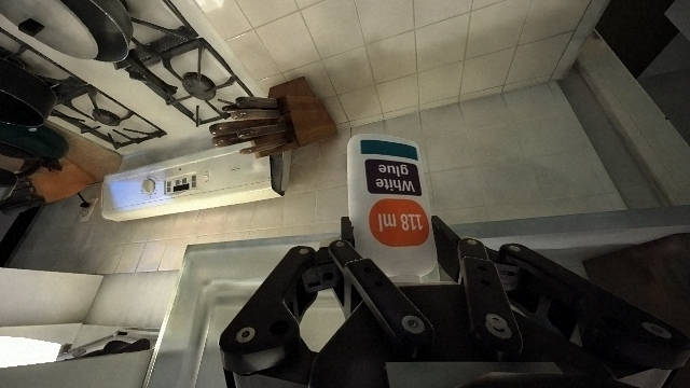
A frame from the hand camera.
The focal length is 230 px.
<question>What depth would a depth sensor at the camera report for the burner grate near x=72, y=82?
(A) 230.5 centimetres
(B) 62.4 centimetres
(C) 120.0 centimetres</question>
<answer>B</answer>
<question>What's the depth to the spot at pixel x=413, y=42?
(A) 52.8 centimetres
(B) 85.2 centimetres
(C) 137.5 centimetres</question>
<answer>A</answer>
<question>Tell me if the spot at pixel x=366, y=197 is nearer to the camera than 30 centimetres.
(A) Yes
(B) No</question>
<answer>A</answer>
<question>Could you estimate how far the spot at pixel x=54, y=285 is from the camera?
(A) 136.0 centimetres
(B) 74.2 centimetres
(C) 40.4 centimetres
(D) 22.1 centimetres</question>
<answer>B</answer>
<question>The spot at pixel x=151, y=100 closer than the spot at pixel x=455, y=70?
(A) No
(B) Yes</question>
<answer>A</answer>
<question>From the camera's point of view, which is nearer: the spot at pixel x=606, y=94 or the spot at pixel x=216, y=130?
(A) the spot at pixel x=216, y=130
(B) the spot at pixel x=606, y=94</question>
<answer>A</answer>
